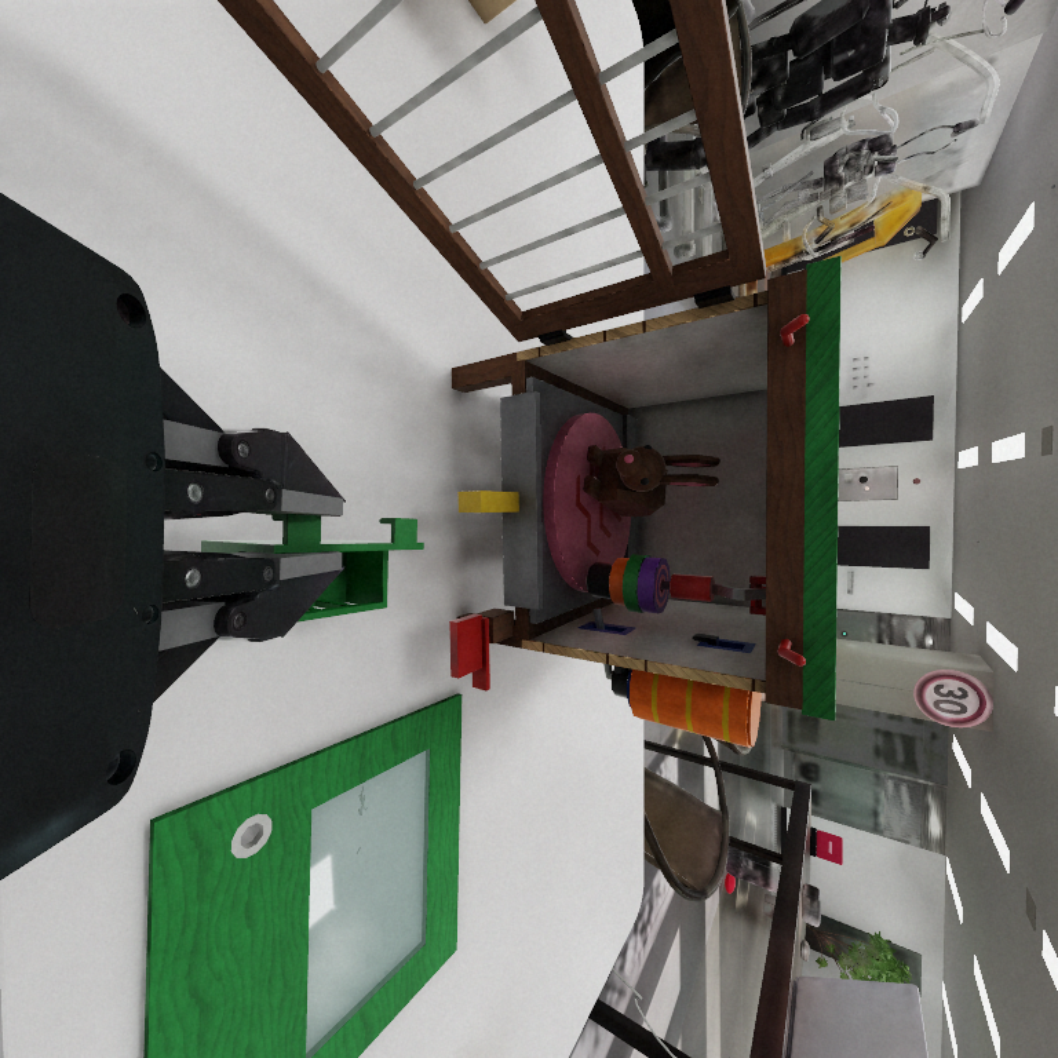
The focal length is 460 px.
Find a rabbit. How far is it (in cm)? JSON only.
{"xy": [621, 486], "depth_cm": 31.0}
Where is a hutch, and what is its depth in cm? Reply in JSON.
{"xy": [736, 379], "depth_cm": 33.0}
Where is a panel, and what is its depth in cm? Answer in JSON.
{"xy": [317, 874], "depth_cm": 23.1}
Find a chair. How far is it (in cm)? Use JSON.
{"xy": [699, 860], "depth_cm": 136.3}
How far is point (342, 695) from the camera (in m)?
0.246
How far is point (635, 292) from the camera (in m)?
0.219
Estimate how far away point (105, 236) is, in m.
0.165
